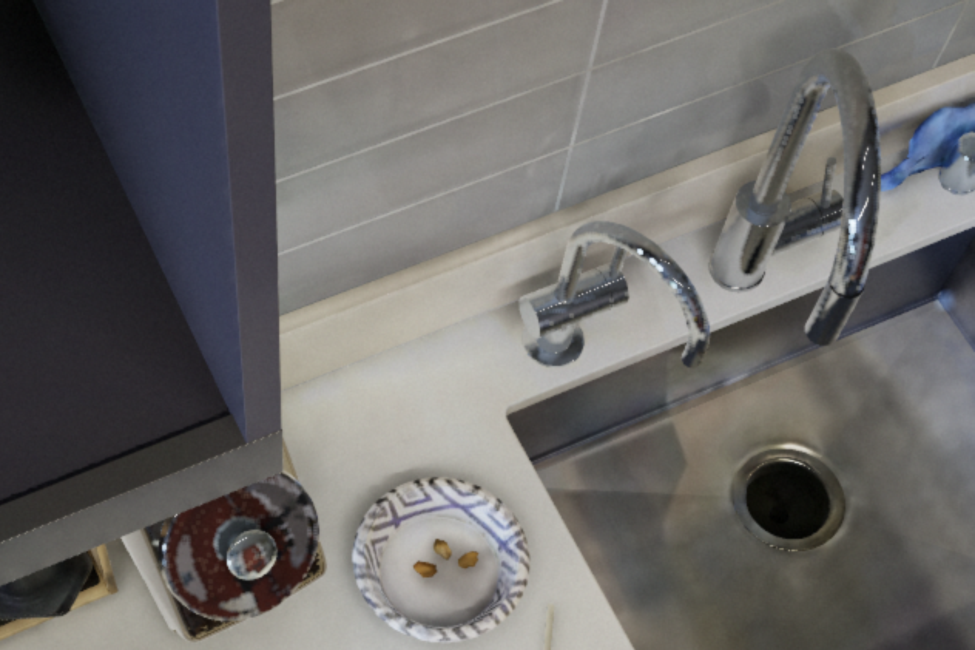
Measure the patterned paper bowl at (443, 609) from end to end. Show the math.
Real size ≈ 15.0 cm
Edges: (353, 559), (530, 559)
Size in the image = 530 - 353 = 177 px
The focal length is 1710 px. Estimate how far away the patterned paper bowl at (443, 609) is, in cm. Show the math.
Distance = focal length * real size / size in the image = 1710 * 15.0 / 177 = 144.9 cm
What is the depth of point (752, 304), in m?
1.619
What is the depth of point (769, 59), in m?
1.467
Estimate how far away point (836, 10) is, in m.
1.445
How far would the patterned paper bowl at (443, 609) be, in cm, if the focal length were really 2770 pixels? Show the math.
Distance = focal length * real size / size in the image = 2770 * 15.0 / 177 = 234.7 cm
